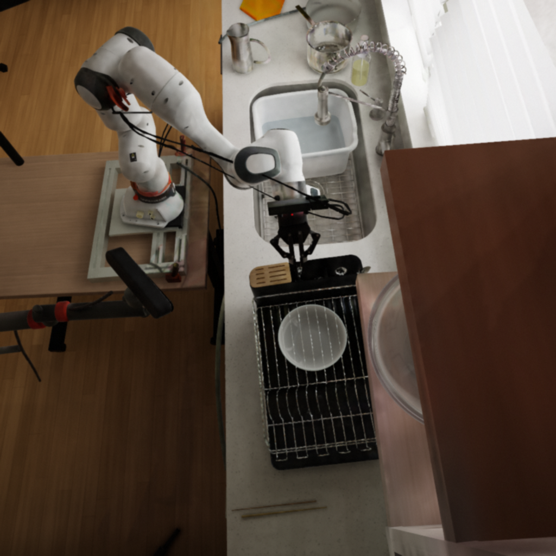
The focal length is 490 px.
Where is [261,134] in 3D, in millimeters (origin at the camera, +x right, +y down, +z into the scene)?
(-64, -555, 1892)

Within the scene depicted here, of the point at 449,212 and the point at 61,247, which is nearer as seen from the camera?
the point at 449,212

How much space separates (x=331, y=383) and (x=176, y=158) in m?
1.095

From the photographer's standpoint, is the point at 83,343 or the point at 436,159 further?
the point at 83,343

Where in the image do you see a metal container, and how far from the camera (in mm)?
(241, 36), 1805 mm

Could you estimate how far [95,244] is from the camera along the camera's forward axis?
1747 millimetres

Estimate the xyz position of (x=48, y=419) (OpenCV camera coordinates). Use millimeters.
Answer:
(-1062, 656, 2253)

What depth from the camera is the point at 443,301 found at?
1.693ft

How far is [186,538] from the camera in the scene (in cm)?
202.1

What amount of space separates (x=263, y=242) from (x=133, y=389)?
116.3 cm

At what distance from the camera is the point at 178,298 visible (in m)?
2.485

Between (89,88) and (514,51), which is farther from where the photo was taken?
(89,88)

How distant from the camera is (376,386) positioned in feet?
2.712

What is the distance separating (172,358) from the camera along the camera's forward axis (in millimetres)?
2351

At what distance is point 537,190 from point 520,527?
1.183ft

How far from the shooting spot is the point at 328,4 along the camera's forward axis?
6.600 ft

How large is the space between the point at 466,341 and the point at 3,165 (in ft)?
6.691

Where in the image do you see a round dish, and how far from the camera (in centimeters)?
[405, 408], 73.1 centimeters

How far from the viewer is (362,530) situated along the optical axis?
1201 millimetres

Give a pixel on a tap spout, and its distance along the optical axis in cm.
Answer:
(324, 114), 150.7 cm
